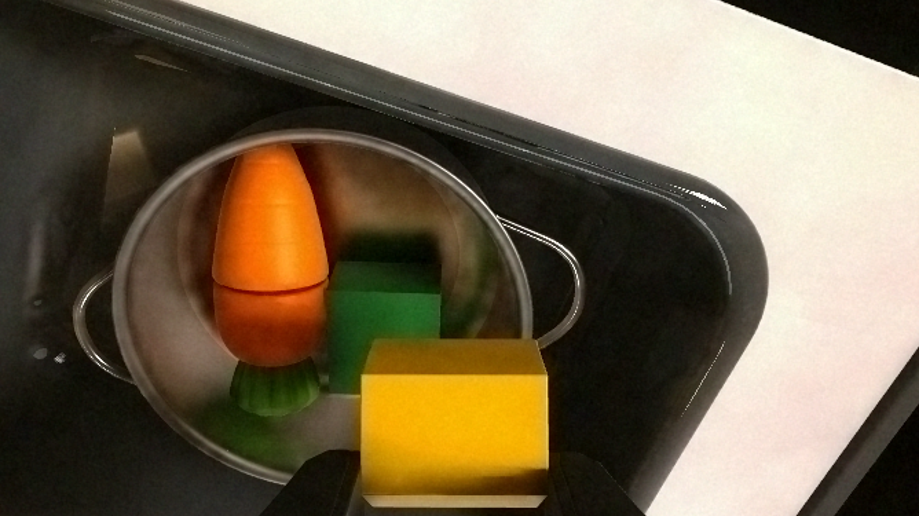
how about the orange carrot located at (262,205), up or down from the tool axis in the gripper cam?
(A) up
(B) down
(A) up
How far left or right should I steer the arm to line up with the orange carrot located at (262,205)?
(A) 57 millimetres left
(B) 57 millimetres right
(A) 57 millimetres left
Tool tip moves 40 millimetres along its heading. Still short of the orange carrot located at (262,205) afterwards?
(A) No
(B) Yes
(B) Yes
